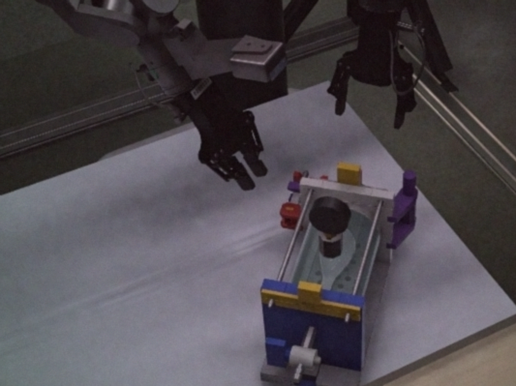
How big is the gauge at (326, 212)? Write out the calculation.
Physical span ≈ 4.6 cm
Opposite edges: (313, 201), (346, 229)
Span in the image = sqrt((346 - 313)^2 + (229 - 201)^2) = 43 px
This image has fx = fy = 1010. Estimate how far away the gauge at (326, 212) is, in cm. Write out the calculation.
Depth = focal length * physical span / span in the image = 1010 * 4.6 / 43 = 108.0 cm
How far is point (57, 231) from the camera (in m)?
1.332
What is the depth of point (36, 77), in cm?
248.7
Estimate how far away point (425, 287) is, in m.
1.248
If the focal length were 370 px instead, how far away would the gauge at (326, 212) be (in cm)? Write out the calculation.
Depth = focal length * physical span / span in the image = 370 * 4.6 / 43 = 39.6 cm
